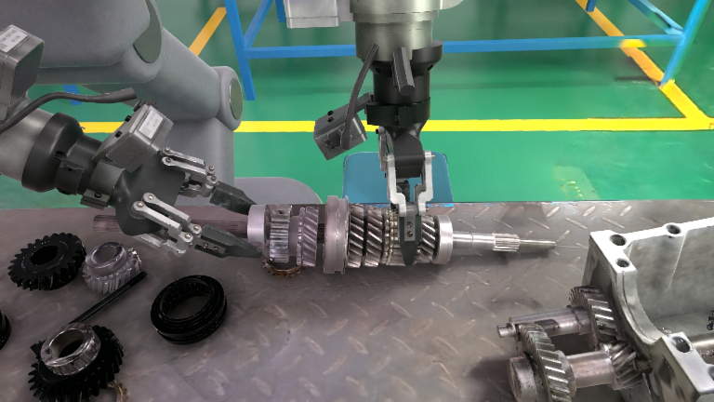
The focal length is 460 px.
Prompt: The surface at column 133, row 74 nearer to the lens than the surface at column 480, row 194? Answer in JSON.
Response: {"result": true}

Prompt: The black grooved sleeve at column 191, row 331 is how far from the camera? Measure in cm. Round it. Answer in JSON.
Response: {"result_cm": 41}

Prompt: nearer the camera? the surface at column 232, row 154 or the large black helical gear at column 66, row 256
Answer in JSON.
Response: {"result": "large black helical gear at column 66, row 256"}

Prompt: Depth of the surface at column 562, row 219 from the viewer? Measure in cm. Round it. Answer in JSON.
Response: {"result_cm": 52}

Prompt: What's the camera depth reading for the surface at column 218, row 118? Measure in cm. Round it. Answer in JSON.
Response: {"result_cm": 107}

